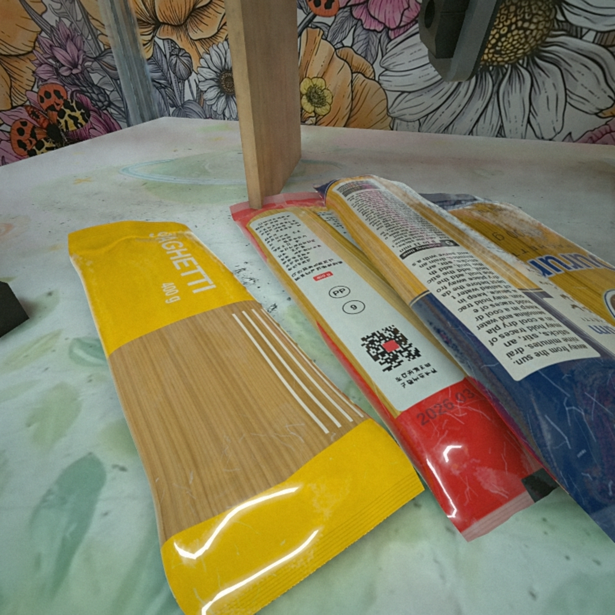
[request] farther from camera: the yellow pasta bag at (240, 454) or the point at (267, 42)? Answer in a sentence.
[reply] Comparing how far the yellow pasta bag at (240, 454) and the point at (267, 42) are from the camera, the farther is the point at (267, 42).
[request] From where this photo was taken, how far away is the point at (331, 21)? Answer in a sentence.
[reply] The distance from the camera to the point at (331, 21) is 22.1 in.
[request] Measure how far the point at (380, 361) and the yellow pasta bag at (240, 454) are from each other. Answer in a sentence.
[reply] The real-world distance between the point at (380, 361) and the yellow pasta bag at (240, 454) is approximately 2.9 in.
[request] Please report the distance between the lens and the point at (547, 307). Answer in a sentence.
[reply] The point at (547, 307) lies at roughly 6.0 in from the camera.
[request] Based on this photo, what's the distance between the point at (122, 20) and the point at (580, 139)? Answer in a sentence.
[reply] The point at (122, 20) and the point at (580, 139) sit about 30.0 in from each other.
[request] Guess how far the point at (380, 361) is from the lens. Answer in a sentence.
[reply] The point at (380, 361) appears at a camera distance of 6.6 in.
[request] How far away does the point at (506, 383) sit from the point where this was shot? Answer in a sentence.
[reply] The estimated depth of the point at (506, 383) from the camera is 4.9 in.
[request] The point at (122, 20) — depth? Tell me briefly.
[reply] The depth of the point at (122, 20) is 25.2 in.
